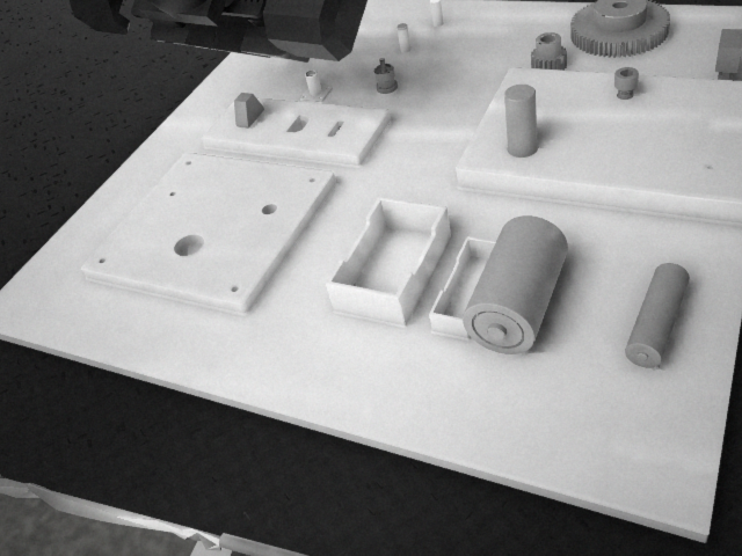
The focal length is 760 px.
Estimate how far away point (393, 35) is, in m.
0.57
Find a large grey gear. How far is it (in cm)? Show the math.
Pixel: (609, 29)
Edge pixels: (570, 28), (668, 28)
Apparent size = 668 - 570 = 98 px
Actual size ≈ 6.2 cm
Distance = focal length * actual size / apparent size = 760 * 6.2 / 98 = 48.1 cm
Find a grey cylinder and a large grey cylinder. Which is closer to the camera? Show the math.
Grey cylinder: pixel (521, 123), depth ≈ 40.2 cm
Large grey cylinder: pixel (503, 319), depth ≈ 32.5 cm
Depths: 32.5 < 40.2
Closer: large grey cylinder
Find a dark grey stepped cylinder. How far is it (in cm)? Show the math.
Pixel: (386, 80)
Edge pixels: (382, 57), (387, 93)
Apparent size = sqrt((387 - 382)^2 + (93 - 57)^2) = 36 px
Actual size ≈ 2.4 cm
Distance = focal length * actual size / apparent size = 760 * 2.4 / 36 = 50.7 cm
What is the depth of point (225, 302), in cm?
38.9
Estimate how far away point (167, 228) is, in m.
0.44
